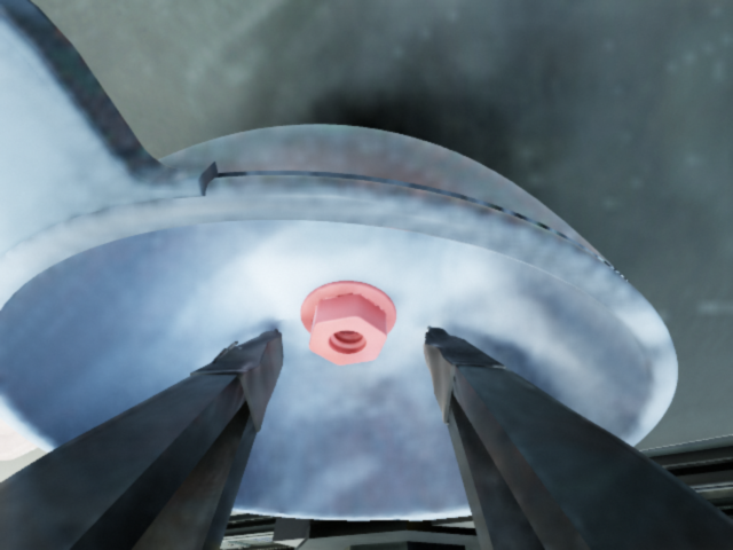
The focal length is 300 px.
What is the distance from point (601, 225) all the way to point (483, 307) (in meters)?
0.04

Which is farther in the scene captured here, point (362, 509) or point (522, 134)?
point (362, 509)

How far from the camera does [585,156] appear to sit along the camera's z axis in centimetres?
7.7

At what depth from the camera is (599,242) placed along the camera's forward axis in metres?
0.10

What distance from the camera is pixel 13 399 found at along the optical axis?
5.0 cm

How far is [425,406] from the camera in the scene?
0.11 metres

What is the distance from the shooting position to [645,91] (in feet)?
0.22

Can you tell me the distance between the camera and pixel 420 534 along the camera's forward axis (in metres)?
0.23

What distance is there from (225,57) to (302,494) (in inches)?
5.00

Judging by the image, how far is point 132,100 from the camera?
6.9 centimetres

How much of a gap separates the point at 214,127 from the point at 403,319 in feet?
0.27

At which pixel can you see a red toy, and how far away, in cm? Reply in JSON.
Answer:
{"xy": [364, 316], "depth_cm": 9.4}

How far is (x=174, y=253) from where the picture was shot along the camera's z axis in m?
0.07

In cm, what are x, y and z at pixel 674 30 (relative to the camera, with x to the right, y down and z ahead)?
(6.2, -4.9, 6.1)

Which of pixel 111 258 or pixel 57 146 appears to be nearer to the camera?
pixel 57 146

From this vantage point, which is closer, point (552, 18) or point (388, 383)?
point (552, 18)

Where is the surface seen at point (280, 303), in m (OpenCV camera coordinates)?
(-0.031, 0.010, 0.107)

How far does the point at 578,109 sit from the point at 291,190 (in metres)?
0.08
